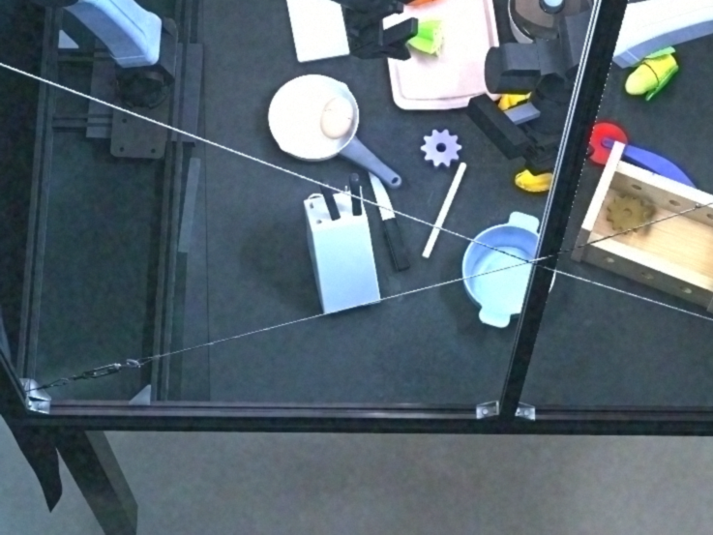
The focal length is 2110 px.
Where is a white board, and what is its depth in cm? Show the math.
Pixel: (327, 37)
Edges: (292, 29), (343, 20)
Apparent span = sqrt((343 - 292)^2 + (29 - 20)^2) = 52 px
Real span ≈ 6.9 cm
Depth = focal length * real span / apparent span = 2110 * 6.9 / 52 = 280.0 cm
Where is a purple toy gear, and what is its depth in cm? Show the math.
Pixel: (451, 141)
Edges: (421, 148), (461, 148)
Apparent span = 461 - 421 = 40 px
Real span ≈ 5.3 cm
Depth = focal length * real span / apparent span = 2110 * 5.3 / 40 = 279.6 cm
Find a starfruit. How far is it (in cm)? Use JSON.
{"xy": [432, 42], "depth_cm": 278.8}
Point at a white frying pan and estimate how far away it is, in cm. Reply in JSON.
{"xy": [296, 114], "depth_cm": 277.8}
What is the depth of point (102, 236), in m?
2.709
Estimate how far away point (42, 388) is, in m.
2.560
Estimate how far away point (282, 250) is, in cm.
271.6
